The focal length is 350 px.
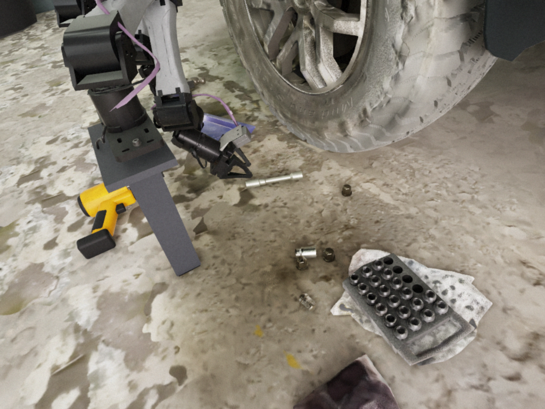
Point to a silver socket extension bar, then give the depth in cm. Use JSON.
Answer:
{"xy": [294, 174], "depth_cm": 92.7}

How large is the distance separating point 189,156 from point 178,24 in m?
1.665

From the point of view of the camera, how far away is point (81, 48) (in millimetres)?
467

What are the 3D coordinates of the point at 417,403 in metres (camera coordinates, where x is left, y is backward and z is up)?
(-0.213, -0.515, -0.292)

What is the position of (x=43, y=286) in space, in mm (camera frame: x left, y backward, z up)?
(514, -787, -183)

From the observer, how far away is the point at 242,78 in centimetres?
151.0

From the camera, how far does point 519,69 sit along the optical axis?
1225 millimetres

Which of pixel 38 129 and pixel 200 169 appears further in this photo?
pixel 38 129

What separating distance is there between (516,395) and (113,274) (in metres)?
0.769

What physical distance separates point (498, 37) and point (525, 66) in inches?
36.25

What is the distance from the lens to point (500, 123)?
1002mm

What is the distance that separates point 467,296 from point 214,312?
18.11 inches

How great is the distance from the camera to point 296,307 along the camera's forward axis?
0.659 metres

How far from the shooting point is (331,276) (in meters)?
0.700

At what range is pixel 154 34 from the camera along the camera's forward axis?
2.344 ft

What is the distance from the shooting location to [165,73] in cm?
73.2

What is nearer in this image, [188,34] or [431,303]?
[431,303]

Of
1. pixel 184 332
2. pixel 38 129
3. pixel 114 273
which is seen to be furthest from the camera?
pixel 38 129
